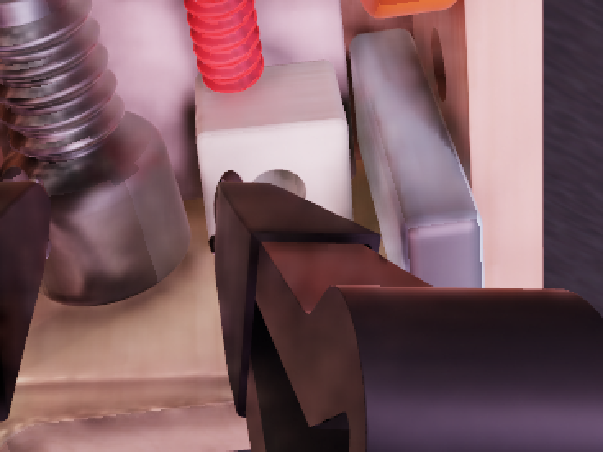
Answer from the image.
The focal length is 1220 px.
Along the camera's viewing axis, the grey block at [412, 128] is 22.5 centimetres out.
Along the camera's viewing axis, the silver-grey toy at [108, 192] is 22.8 centimetres out.
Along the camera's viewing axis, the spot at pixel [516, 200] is 21.7 centimetres out.
